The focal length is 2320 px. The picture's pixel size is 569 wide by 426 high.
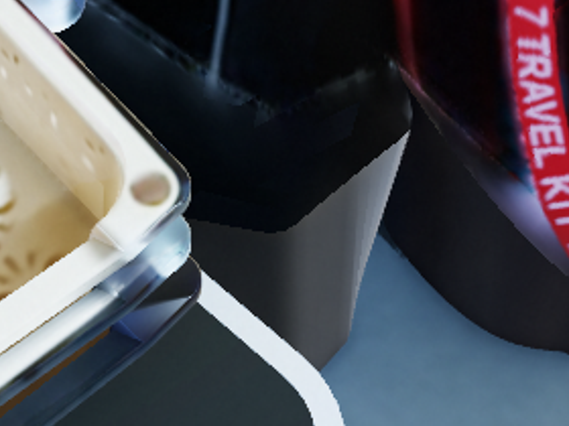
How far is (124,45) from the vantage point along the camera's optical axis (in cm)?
137.5

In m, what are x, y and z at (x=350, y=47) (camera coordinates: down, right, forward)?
(-0.107, 0.043, 1.495)

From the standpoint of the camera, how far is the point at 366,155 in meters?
1.51

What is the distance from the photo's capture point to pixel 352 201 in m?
1.53

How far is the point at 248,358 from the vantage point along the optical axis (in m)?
0.91

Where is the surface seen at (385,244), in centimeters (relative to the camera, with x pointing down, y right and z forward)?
(2.5, 7.8, 180.6)

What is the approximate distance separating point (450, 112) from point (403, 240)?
28.2 cm

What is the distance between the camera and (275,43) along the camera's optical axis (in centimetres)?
143.4

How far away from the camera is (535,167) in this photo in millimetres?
1510

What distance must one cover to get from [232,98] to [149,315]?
1.886 ft

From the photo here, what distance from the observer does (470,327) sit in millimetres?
1772

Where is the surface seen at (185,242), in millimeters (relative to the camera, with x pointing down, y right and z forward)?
(10, -35, 816)

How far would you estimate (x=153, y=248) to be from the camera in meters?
0.81

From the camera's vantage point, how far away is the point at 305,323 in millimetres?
1625
